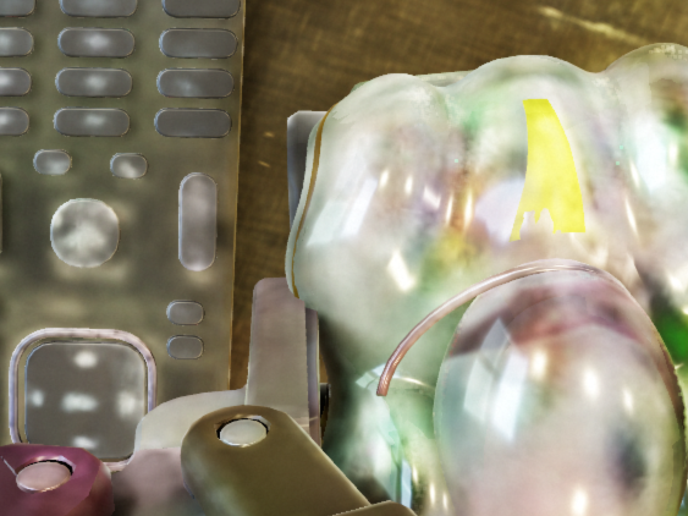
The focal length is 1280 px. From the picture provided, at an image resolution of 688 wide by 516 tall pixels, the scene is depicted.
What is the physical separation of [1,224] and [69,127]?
0.068 ft

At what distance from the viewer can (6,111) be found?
218 millimetres

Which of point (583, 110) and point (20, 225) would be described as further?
point (20, 225)

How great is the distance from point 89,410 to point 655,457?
119 mm

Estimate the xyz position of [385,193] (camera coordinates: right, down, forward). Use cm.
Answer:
(0.5, -0.7, 14.5)

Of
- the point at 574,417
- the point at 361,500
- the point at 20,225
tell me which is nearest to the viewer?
the point at 361,500

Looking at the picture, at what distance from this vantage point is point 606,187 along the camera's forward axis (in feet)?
0.483

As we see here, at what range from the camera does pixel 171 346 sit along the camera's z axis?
224mm

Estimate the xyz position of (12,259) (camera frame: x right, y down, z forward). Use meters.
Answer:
(-0.058, 0.000, 0.224)

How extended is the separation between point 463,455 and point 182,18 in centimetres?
10.9

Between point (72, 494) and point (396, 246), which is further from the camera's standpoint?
point (396, 246)

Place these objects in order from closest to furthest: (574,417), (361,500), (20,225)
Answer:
1. (361,500)
2. (574,417)
3. (20,225)

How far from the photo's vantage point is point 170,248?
0.223m

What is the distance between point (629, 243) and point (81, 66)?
111 mm

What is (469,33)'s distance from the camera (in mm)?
240

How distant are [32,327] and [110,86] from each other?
4.5cm

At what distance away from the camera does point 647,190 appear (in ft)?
0.483

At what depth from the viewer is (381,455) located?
0.145 meters

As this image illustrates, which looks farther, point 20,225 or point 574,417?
point 20,225

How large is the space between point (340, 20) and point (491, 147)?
0.320 feet

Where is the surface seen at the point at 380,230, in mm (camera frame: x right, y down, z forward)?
(4, -3, 145)

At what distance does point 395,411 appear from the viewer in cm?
14.6

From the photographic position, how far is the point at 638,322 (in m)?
0.138
